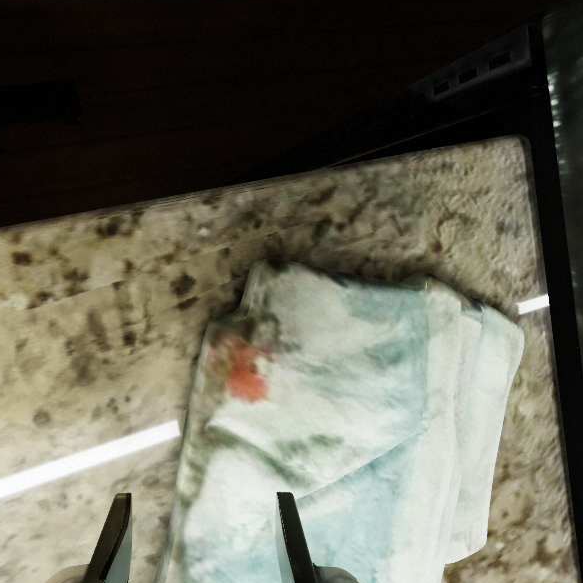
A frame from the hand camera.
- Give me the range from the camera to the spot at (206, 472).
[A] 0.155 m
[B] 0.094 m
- [A]
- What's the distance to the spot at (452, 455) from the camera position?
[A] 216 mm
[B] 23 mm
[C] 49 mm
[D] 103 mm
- [A]
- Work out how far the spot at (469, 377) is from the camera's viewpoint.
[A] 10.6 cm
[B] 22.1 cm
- [B]
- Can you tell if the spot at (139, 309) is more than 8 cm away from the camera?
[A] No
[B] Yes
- [B]
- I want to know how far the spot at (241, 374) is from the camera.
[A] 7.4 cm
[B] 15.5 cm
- [B]
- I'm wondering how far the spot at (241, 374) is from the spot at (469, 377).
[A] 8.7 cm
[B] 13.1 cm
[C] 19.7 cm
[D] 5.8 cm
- [B]
